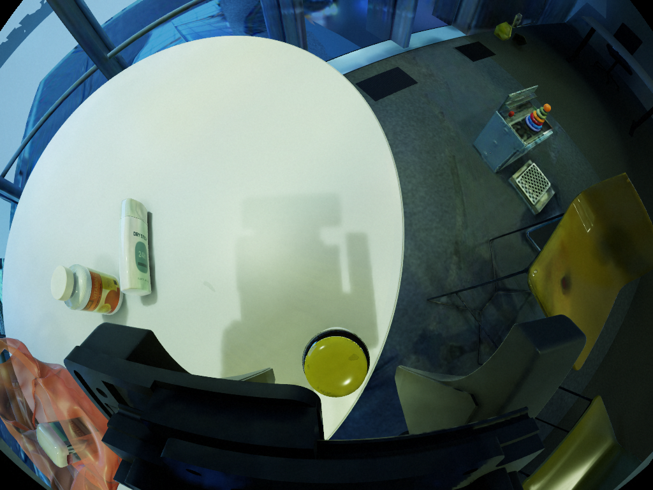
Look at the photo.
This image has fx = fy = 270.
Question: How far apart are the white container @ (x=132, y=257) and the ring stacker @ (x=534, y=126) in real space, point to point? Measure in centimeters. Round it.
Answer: About 179 cm

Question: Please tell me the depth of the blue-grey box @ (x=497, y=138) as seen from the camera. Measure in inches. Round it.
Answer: About 51 in

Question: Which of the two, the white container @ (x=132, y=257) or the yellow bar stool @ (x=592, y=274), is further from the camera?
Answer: The yellow bar stool

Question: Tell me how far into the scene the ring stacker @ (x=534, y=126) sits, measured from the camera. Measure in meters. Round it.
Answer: About 1.11 m

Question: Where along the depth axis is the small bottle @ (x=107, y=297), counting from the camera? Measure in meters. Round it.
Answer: About 0.25 m

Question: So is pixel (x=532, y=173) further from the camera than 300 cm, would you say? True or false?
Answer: False

